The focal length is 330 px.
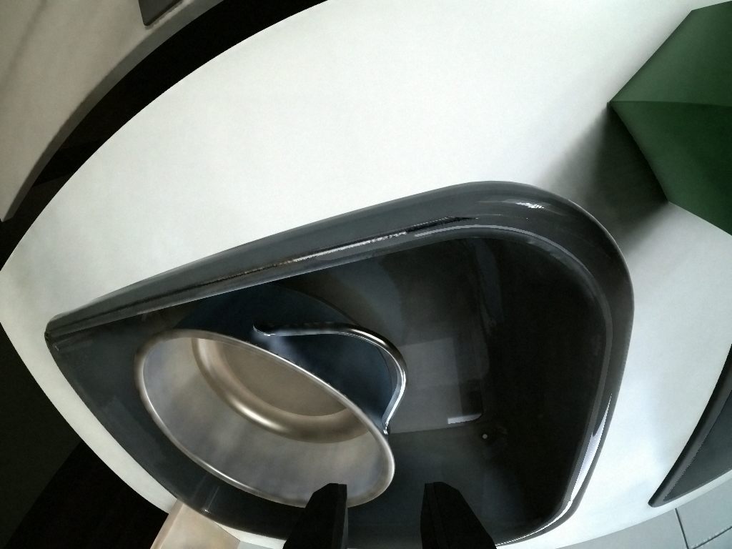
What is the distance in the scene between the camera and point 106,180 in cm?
6.8

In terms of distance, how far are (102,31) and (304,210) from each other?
0.282m

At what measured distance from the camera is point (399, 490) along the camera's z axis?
161mm

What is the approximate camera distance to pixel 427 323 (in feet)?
0.462

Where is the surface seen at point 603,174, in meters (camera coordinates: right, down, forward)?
(0.046, -0.019, 0.050)

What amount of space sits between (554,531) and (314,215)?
7.78 inches

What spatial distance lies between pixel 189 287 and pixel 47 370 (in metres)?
0.197

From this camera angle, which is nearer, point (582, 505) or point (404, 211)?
point (404, 211)

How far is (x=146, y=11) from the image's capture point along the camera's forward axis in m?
0.138

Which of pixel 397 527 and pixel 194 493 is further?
pixel 194 493

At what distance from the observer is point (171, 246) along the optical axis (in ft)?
0.242

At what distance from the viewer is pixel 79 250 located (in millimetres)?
82

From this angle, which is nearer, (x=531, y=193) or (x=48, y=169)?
(x=531, y=193)

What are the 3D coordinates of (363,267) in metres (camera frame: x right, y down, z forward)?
(-0.001, -0.003, 0.134)

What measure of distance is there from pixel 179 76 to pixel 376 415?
779 millimetres

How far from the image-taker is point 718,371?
62 millimetres

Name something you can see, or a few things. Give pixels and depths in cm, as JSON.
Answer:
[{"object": "pot", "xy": [254, 414], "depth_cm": 18.6}]

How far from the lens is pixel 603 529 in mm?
120
